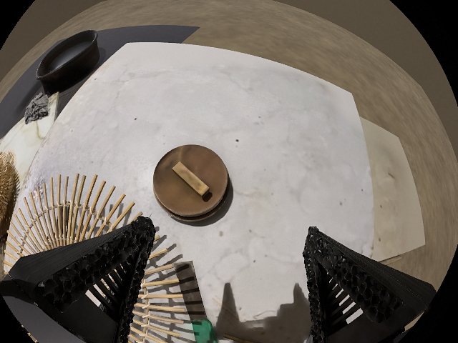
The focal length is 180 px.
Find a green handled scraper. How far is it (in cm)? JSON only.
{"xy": [209, 336], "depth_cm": 17.3}
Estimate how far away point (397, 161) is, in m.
0.58
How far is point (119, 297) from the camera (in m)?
0.06
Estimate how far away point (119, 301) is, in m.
0.06
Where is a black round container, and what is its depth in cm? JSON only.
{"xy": [74, 65], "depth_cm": 51.6}
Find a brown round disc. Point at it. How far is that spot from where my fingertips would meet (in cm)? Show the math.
Where the fingertips would meet: at (229, 234), depth: about 9.6 cm
Brown round disc: at (184, 176), depth: about 23.1 cm
Forward = object depth - fingertip depth = 23.1 - 9.6 = 13.5 cm
Right of the fingertips: about -5.8 cm
Down from the fingertips: about -2.9 cm
Total distance = sqrt(forward^2 + right^2 + down^2) = sqrt(13.5^2 + (-5.8)^2 + (-2.9)^2) = 15.0 cm
